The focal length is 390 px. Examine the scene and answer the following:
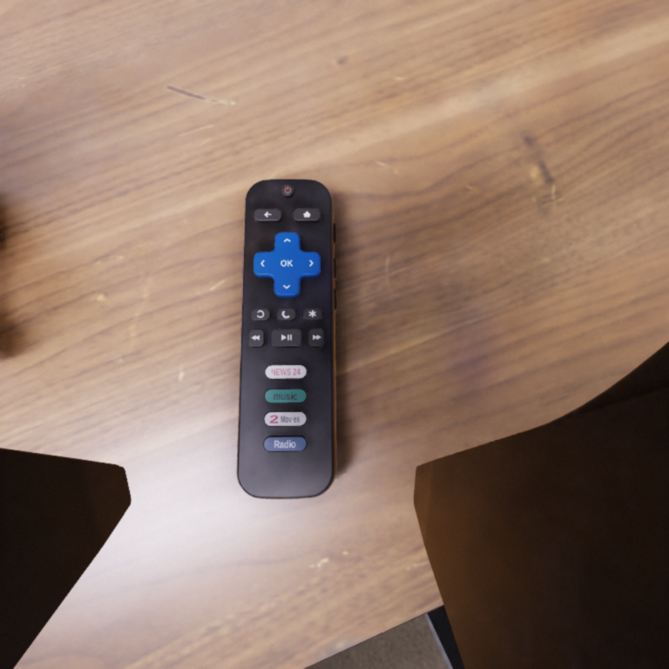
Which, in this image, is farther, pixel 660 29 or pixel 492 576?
pixel 660 29

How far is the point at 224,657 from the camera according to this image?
164mm

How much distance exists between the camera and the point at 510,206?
20.1 centimetres

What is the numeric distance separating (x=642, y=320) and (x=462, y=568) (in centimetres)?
18.6

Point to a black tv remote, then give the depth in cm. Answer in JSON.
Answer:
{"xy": [296, 269], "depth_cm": 17.0}

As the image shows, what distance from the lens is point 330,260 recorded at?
0.174 m

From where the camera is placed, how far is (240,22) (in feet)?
0.712

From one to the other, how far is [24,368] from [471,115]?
258mm

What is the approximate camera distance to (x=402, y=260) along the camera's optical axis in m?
0.195

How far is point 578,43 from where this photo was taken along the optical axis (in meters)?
0.218

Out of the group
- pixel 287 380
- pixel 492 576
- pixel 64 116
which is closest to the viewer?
pixel 492 576

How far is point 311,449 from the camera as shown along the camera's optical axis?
6.29 inches

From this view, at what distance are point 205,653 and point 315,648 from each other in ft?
0.153

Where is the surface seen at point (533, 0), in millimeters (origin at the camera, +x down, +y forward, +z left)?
(-190, 222, -113)

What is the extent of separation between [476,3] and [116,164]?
0.218 m

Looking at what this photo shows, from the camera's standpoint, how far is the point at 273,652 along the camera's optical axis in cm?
16.5

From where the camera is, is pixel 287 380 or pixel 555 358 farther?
pixel 555 358

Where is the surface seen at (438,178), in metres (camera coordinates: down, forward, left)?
(-0.081, 0.203, -0.054)
